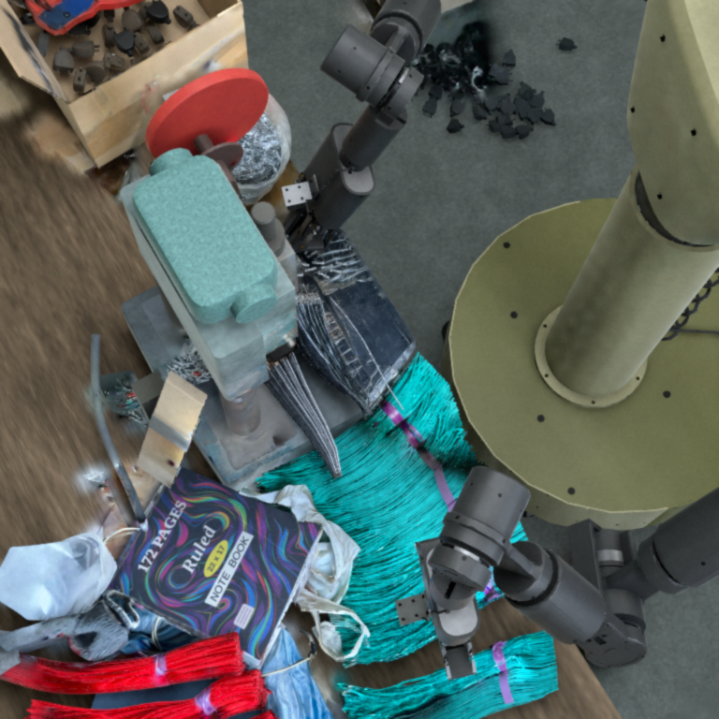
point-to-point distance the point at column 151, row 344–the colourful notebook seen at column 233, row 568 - 0.31 m
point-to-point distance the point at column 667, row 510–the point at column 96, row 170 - 1.06 m
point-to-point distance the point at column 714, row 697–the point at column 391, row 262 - 1.04 m
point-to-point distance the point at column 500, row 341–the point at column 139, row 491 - 0.73 m
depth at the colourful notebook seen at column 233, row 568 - 1.50 m
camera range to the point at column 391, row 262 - 2.47 m
